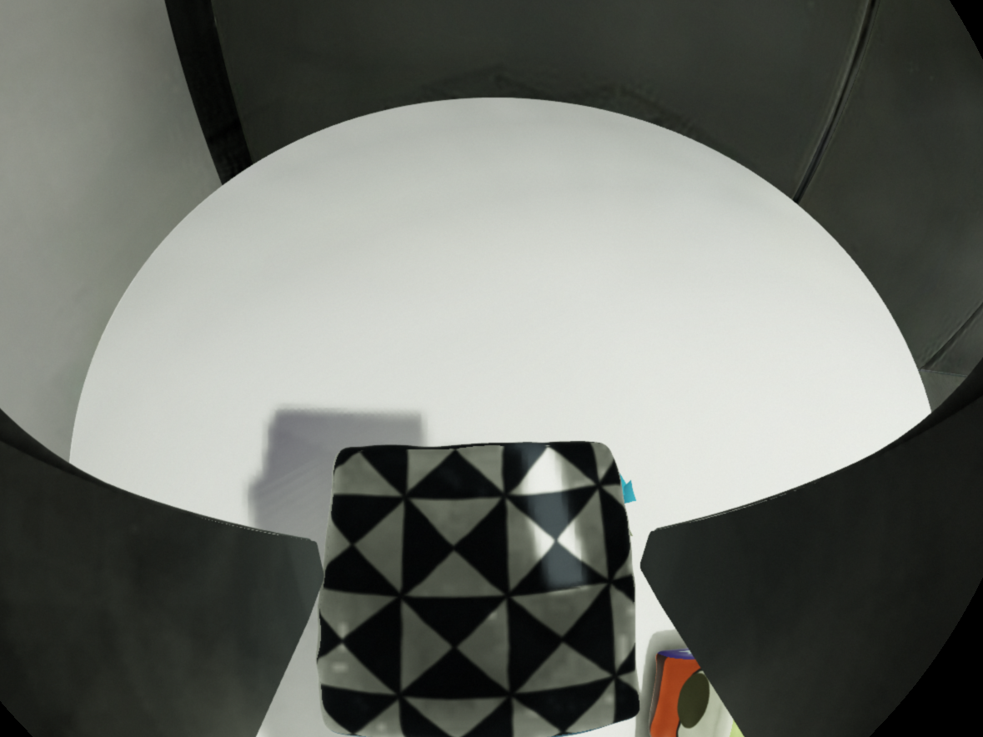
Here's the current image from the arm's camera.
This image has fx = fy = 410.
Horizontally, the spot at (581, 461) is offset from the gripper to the right.
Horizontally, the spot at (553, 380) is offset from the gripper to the right.
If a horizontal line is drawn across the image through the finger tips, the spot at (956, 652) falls below it.
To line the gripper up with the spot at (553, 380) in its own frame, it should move 2.7 inches to the right and 1.1 inches down.
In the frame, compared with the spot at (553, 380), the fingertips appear lower.
